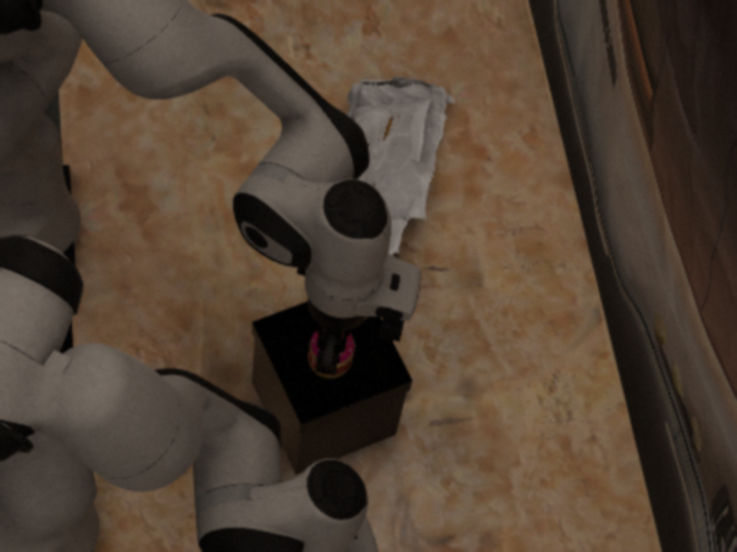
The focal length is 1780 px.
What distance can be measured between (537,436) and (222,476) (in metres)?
0.615

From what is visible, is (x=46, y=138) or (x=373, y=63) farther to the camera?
(x=373, y=63)

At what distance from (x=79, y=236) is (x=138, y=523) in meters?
0.428

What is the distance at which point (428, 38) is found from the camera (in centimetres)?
266.4

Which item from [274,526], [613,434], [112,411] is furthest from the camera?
[613,434]

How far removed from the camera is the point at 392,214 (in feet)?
8.144

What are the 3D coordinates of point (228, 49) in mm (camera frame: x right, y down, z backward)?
(-148, -238, -1877)

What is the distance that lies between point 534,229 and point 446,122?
0.211 m

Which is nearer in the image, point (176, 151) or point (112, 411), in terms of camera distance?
point (112, 411)

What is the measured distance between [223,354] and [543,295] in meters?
0.451

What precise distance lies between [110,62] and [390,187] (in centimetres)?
74.1

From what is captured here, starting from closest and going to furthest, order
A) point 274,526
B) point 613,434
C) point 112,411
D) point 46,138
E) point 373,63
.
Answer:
point 112,411
point 274,526
point 46,138
point 613,434
point 373,63

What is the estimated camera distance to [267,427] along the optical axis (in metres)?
1.933

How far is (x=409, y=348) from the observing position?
2.418 meters

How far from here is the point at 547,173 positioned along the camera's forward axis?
2569 mm

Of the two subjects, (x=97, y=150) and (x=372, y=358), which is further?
(x=97, y=150)

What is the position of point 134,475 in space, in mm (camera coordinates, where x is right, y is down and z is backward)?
(-219, 187, -1673)

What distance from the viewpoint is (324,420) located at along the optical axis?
7.162ft

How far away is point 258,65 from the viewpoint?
75.47 inches

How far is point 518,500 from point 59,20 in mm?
846

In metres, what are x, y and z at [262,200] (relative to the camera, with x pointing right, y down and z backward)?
(-0.114, -0.082, -1.928)

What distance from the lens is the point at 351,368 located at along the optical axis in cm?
223.2

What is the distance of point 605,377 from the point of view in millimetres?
2422
